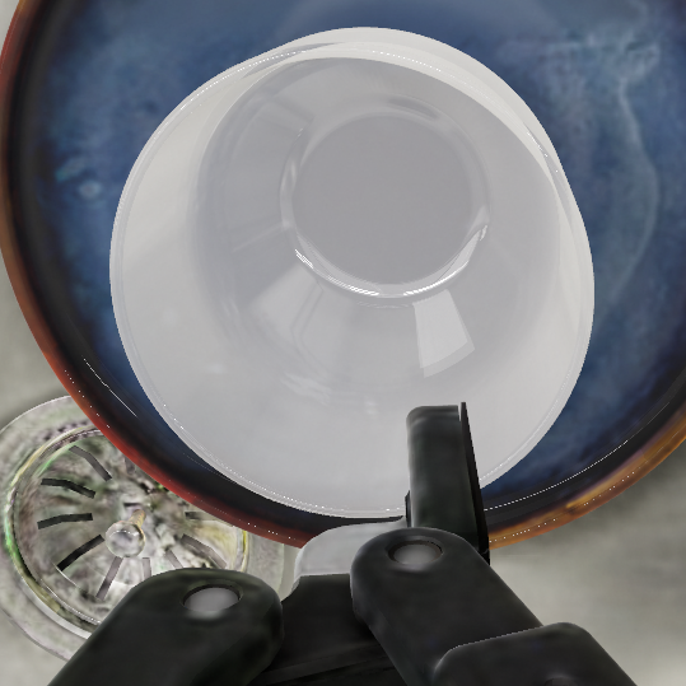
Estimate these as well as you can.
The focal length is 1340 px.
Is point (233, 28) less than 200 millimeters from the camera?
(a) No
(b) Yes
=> a
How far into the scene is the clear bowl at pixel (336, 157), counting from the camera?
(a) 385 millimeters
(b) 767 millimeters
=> a
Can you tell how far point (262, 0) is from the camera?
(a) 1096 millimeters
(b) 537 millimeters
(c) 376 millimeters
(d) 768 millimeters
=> c
